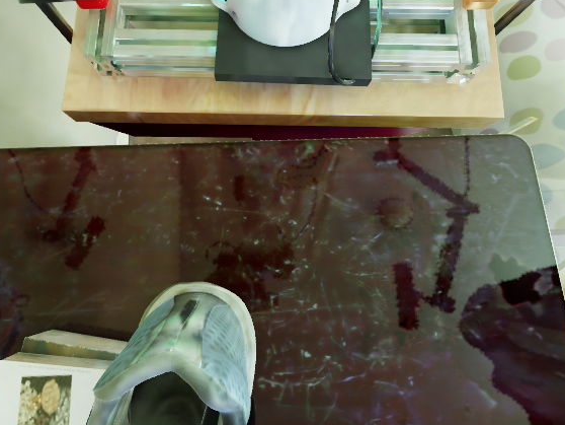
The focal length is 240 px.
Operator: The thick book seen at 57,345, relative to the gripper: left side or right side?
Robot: left
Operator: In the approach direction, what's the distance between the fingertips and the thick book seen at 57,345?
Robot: 116 mm
